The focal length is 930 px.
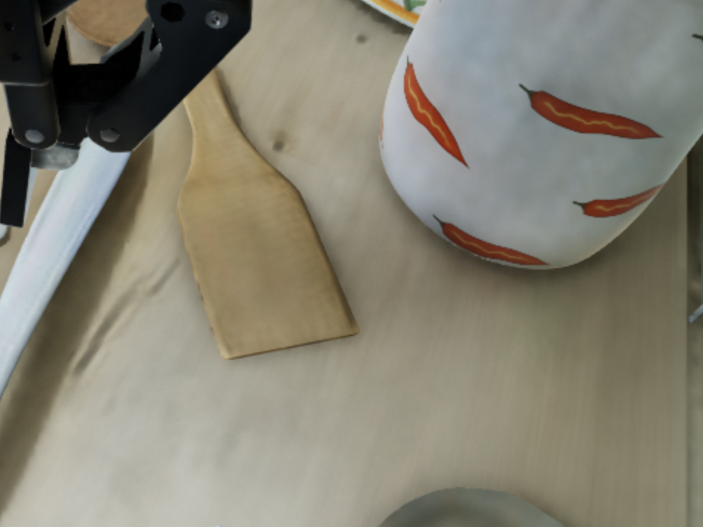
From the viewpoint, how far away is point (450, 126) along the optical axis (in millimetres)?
398

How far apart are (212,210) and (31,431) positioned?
12.3 cm

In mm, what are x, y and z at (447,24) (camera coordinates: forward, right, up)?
(384, 40, 100)

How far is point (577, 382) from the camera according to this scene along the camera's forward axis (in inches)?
16.43

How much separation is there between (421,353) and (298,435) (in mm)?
69

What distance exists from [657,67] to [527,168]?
0.225 ft

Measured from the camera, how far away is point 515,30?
352mm

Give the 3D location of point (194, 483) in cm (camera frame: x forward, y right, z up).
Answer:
(33.9, -5.7, -7.8)

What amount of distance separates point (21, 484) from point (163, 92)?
169mm

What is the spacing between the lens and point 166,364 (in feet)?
1.19

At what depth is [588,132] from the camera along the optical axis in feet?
1.21

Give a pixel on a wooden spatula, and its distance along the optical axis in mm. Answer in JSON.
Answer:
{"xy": [228, 190], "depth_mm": 413}

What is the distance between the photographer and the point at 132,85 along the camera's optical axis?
218mm

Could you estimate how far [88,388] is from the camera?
0.35 meters

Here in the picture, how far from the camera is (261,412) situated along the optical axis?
36.3 centimetres
